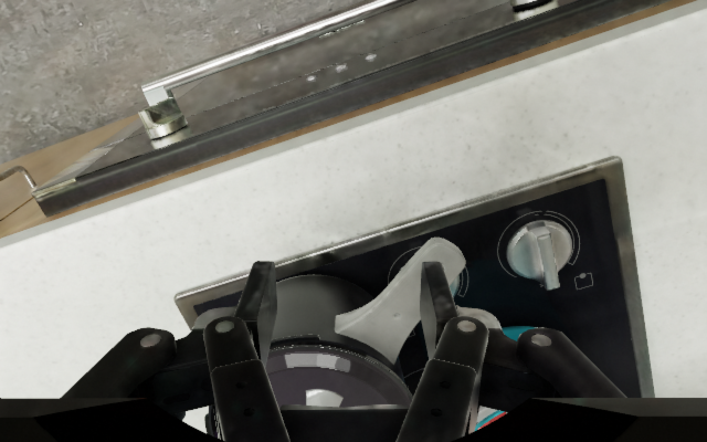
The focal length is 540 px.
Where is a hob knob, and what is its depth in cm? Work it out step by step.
Pixel: (529, 243)
Edge pixels: (509, 241), (567, 261)
Apparent size = sqrt((567 - 509)^2 + (261 - 241)^2) = 61 px
Actual size: about 4.1 cm
Depth = focal length * actual size / apparent size = 540 * 4.1 / 61 = 36.3 cm
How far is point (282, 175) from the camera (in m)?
0.336
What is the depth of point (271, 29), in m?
1.129
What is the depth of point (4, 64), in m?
1.148
